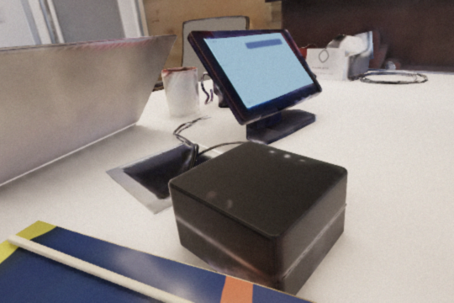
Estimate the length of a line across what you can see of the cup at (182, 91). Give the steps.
True size: about 7.9 cm
Edge pixels: (165, 93), (199, 91)
Size in pixels = sqrt((199 - 165)^2 + (93 - 91)^2) = 34 px
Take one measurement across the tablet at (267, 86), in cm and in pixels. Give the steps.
True size: about 22.1 cm
Edge pixels: (234, 30), (295, 132)
Size in pixels = sqrt((295 - 234)^2 + (132 - 30)^2) = 119 px
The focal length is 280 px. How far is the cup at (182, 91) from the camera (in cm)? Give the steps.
Distance = focal length * true size / size in pixels = 280 * 7.9 / 34 = 65.1 cm
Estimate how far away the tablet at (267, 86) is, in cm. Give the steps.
Distance = focal length * true size / size in pixels = 280 * 22.1 / 119 = 52.0 cm
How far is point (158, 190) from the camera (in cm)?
36.1
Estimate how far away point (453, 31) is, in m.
0.890
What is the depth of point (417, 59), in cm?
98.4
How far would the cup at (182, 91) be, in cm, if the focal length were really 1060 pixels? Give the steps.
Distance = focal length * true size / size in pixels = 1060 * 7.9 / 34 = 246.3 cm
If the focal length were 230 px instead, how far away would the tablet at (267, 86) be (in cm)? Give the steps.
Distance = focal length * true size / size in pixels = 230 * 22.1 / 119 = 42.7 cm
